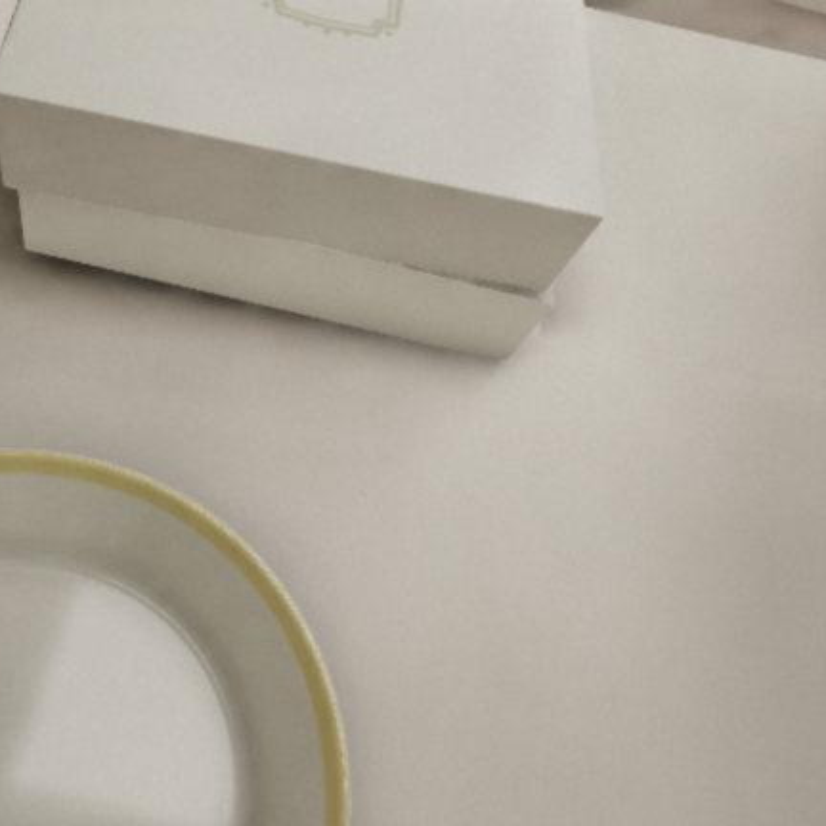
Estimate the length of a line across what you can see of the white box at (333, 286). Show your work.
Real span ≈ 19.5 cm
Opposite edges: (23, 233), (541, 322)
Span in the image = √((541 − 23)² + (322 − 233)²) = 526 px
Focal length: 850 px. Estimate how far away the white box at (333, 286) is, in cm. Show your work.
Distance = focal length × real span / span in the image = 850 × 19.5 / 526 = 31.5 cm
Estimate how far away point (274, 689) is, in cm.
25.1
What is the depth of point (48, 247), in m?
0.314
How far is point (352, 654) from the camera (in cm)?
28.2
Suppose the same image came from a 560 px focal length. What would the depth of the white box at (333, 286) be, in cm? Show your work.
Distance = focal length × real span / span in the image = 560 × 19.5 / 526 = 20.8 cm
